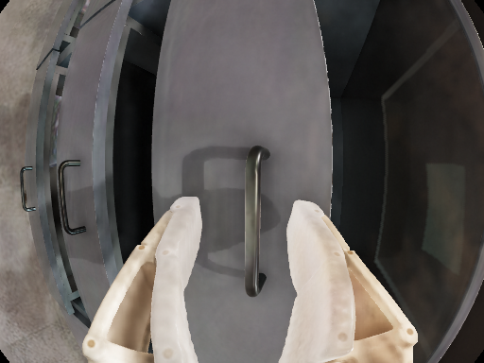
The drawer seen at column 94, row 7 closer than 700mm to the fingertips? Yep.
Is it a move to the right to line the TCP up with the spot at pixel column 386, row 259? Yep.
Is the spot at pixel column 167, row 84 leftward or rightward of the gripper? Answer in a sentence. With respect to the fingers, the spot at pixel column 167, row 84 is located on the left.
Give me the side offset to the spot at pixel column 384, row 88, measured from the fingertips. Answer in a sentence. The left/right displacement of the spot at pixel column 384, row 88 relative to the tool tip is 217mm right.
